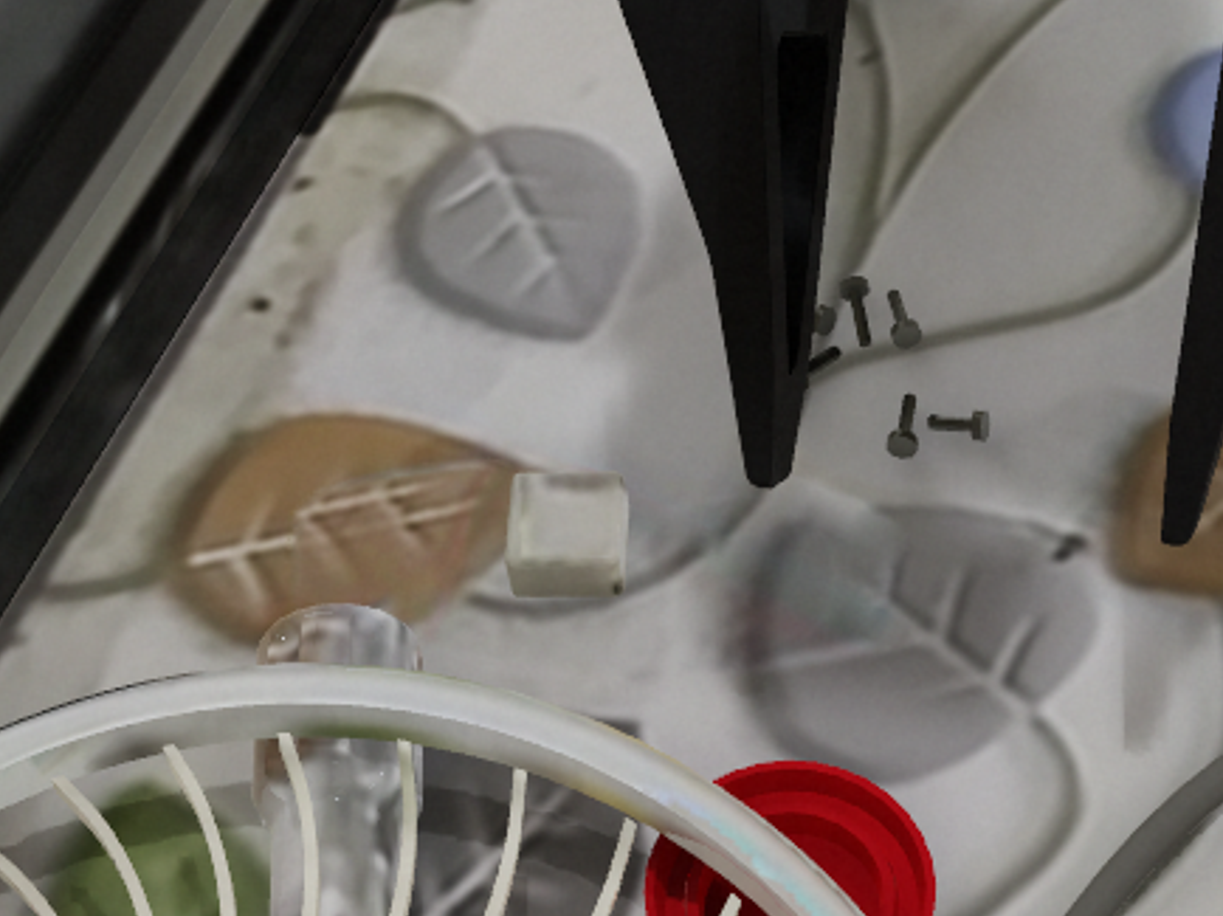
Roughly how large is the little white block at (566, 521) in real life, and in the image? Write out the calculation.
Actual size ~ 1.9 cm
Edge pixels: (566, 471), (566, 596)
Size in the image = 596 - 471 = 125 px
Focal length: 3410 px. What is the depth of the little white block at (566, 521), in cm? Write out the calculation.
Distance = focal length * actual size / size in the image = 3410 * 1.9 / 125 = 51.8 cm
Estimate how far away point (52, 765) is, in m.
0.465
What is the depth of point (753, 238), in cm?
43.1
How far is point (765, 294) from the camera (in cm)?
43.4
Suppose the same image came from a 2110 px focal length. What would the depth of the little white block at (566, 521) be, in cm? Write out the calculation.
Distance = focal length * actual size / size in the image = 2110 * 1.9 / 125 = 32.1 cm
